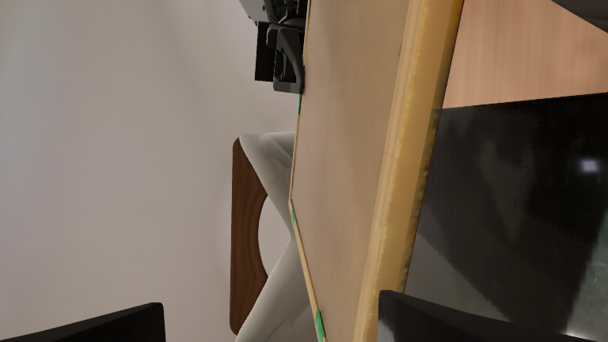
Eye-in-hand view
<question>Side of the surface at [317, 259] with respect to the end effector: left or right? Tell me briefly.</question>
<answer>Measured against the claw, the surface at [317, 259] lies right.</answer>
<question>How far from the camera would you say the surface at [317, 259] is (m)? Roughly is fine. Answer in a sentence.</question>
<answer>The z-distance from the camera to the surface at [317, 259] is 0.27 m.</answer>
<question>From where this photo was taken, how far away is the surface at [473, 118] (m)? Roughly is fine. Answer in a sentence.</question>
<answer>Relative to the camera, the surface at [473, 118] sits at a depth of 0.37 m.</answer>
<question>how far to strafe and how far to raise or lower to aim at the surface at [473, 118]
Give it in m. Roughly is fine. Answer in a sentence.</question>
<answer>You point straight at the surface at [473, 118] after moving 0.17 m right and 0.03 m up.</answer>
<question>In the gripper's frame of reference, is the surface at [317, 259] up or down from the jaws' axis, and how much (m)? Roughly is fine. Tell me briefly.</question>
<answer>Move 0.06 m down.</answer>
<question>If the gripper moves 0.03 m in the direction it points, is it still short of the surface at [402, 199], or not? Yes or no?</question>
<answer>Yes.</answer>
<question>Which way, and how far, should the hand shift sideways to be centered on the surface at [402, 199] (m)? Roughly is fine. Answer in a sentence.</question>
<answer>Laterally, the surface at [402, 199] lies away from the gripper tips by 0.04 m right.</answer>
